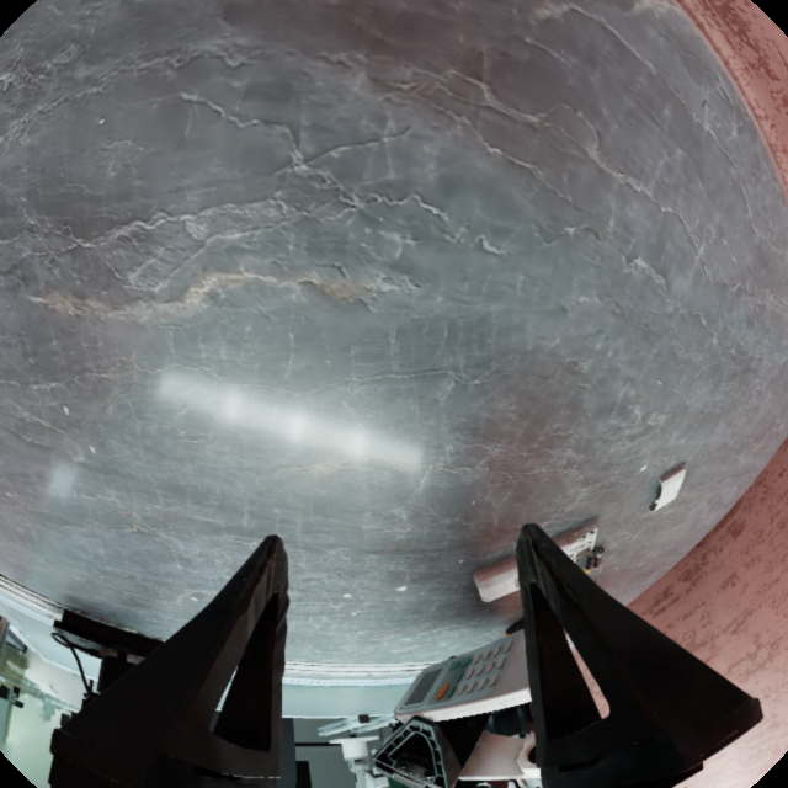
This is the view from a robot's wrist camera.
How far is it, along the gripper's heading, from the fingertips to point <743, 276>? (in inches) Point <743, 276>: 5.3 in.
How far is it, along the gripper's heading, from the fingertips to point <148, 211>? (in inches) Point <148, 211>: 2.9 in.
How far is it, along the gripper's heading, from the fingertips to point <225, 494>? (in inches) Point <225, 494>: 3.2 in.
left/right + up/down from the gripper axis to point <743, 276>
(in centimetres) The gripper should go 26.4 cm to the right and 7.5 cm up.
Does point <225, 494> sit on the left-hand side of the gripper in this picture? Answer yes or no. yes
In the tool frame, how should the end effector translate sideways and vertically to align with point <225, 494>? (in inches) In the tool frame, pointing the fingers straight at point <225, 494> calls for a shift of 4.0 in to the left and 2.5 in down.
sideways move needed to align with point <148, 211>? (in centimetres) Just about 10.1 cm to the left.
